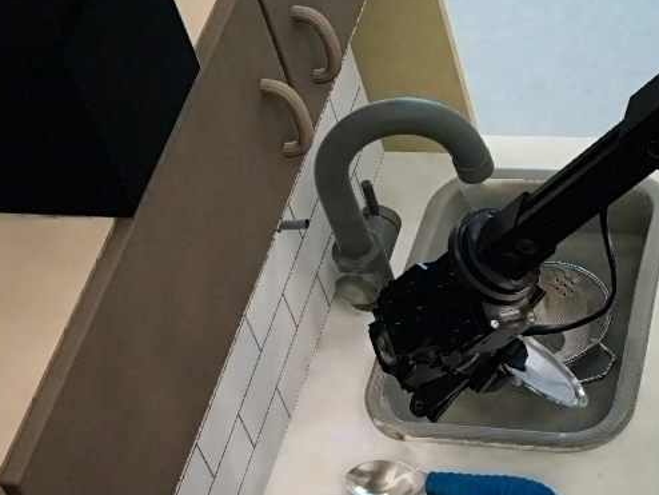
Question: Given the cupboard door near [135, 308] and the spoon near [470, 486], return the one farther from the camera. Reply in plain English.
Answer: The more distant is the spoon.

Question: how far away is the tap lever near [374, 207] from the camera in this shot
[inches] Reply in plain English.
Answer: Its depth is about 50.6 in.

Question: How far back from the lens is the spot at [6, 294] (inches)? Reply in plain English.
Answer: I'd estimate 29.8 in.

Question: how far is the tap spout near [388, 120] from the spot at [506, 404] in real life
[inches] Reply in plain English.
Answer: My estimate is 9.6 in.

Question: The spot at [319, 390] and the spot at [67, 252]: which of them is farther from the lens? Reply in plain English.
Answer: The spot at [319, 390], it's more distant.

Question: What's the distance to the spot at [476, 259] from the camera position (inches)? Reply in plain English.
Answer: That's 33.9 in.

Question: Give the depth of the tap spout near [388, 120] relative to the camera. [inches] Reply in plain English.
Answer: Close to 45.6 in.

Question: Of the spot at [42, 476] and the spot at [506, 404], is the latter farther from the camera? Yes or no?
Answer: yes

